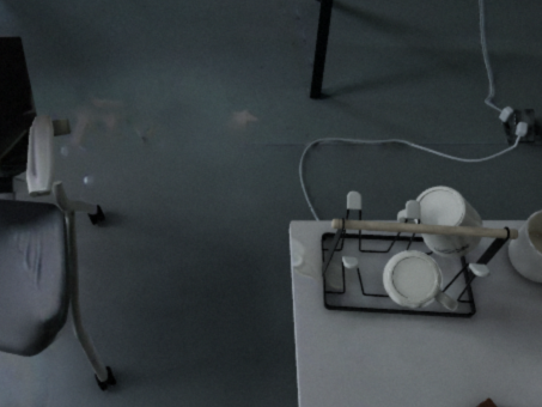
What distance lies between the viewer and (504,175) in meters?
1.920

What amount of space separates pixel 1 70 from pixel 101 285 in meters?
0.727

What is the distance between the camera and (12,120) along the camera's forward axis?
1.294 m

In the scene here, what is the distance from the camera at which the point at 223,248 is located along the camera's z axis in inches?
68.93

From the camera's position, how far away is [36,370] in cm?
154.9

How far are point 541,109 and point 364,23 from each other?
2.325 feet

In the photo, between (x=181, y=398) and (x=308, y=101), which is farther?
(x=308, y=101)

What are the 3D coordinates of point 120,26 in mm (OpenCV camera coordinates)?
(-586, -686, 2211)

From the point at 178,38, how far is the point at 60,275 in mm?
1267

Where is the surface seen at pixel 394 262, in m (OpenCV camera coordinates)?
(0.155, 0.074, 0.753)

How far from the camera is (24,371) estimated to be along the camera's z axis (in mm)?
1546

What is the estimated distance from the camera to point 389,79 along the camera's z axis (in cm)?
211.4

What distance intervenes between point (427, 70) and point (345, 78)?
1.003 ft

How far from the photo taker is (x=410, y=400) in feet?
2.684

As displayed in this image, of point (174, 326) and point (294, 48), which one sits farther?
point (294, 48)

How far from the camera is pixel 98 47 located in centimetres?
215.3

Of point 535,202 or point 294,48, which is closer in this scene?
point 535,202
